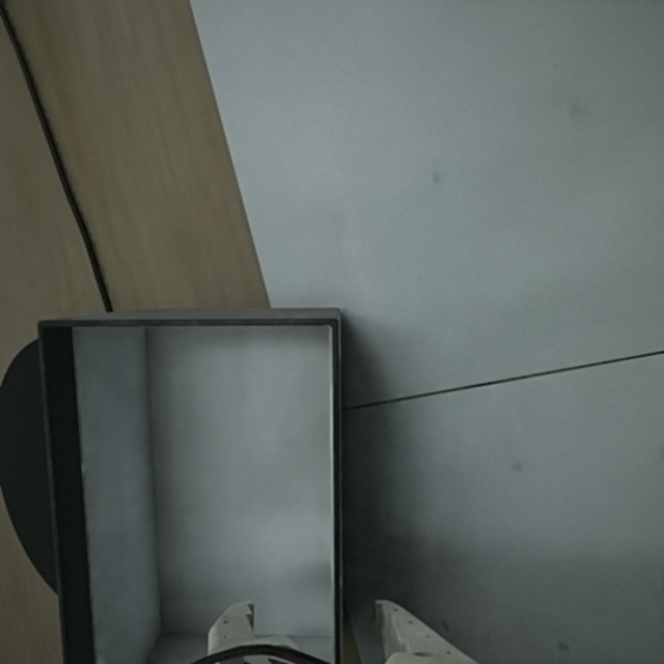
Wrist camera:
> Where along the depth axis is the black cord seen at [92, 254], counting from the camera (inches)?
10.1 inches from the camera.
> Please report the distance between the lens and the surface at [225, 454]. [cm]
Around 18.7 centimeters.
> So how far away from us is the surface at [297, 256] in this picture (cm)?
19.0 centimeters.
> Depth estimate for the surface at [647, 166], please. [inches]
Looks like 5.1 inches.
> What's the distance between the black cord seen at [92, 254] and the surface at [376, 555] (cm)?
Approximately 22.0 centimeters.
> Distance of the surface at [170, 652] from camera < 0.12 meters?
nope
